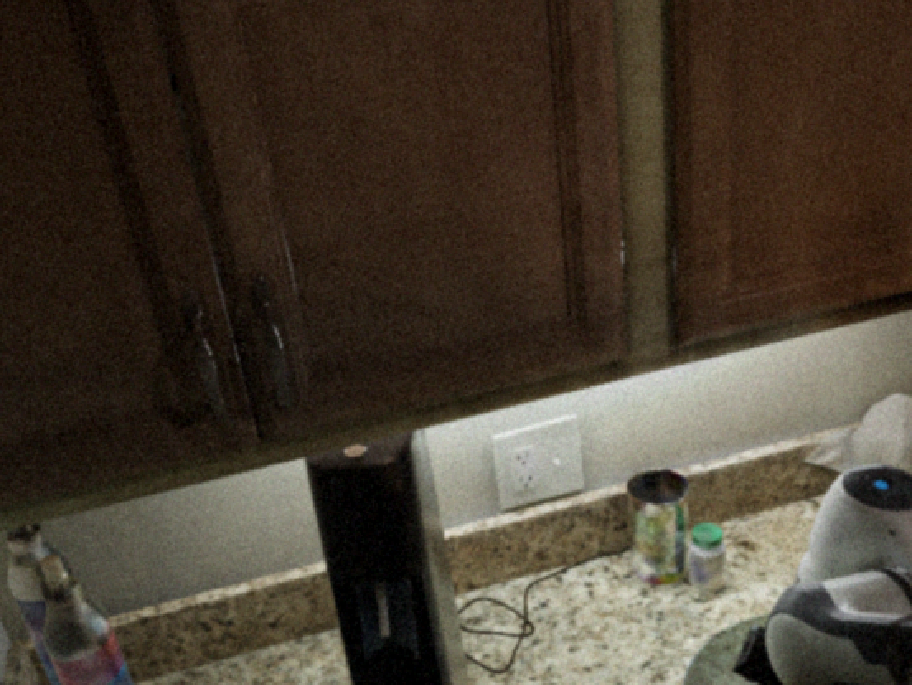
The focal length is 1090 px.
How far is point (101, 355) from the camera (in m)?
0.91
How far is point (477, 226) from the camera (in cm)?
95.2
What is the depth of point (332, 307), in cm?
94.9
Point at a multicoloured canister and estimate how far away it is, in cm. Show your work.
Location: (658, 527)
Edges: (658, 469), (658, 584)
Size in the image = 584 - 469 = 115 px
Real size ≈ 15.8 cm
Depth = focal length * real size / size in the image = 1090 * 15.8 / 115 = 149.8 cm
